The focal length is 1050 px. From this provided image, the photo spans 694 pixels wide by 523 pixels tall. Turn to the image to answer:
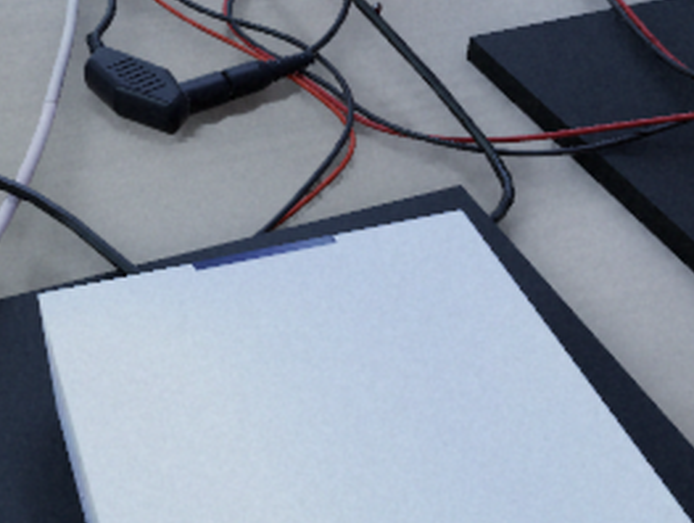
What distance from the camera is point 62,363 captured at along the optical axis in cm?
18.9

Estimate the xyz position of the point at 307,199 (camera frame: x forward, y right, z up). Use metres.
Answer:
(0.296, -0.011, 0.017)

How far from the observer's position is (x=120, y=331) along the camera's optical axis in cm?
19.6

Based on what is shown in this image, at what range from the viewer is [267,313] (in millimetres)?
203

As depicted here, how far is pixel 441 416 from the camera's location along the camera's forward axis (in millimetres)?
186

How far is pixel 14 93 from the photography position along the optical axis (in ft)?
1.076

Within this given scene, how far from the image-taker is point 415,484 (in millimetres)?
175

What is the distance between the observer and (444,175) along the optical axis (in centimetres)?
31.3

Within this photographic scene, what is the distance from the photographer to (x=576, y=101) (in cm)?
33.3

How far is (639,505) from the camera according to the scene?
17.5 cm
